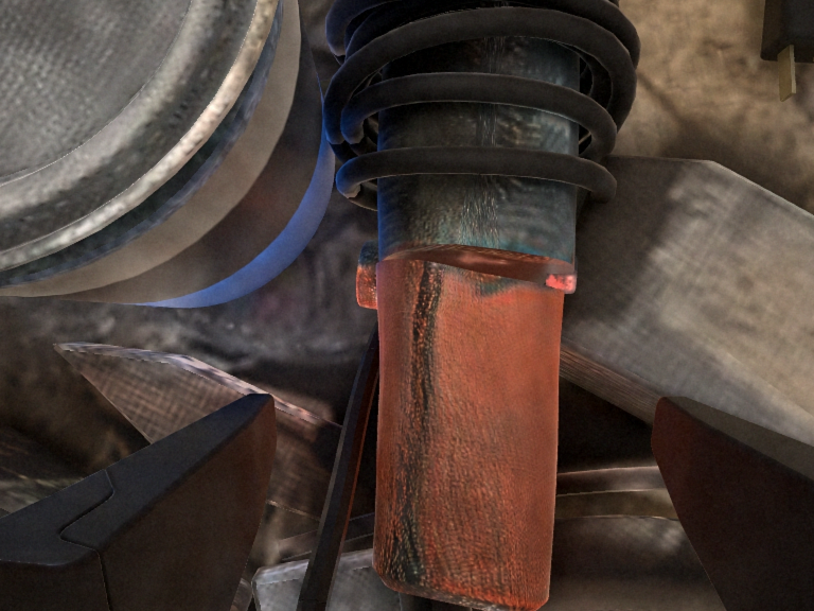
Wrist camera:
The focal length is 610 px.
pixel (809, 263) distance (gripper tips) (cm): 11
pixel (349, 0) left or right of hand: left
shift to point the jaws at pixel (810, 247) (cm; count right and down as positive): 9, -2
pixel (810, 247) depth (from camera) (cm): 16
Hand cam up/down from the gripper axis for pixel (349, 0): up
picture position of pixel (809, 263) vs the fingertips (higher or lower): higher
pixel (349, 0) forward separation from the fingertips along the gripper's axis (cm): 6
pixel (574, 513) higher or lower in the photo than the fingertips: lower
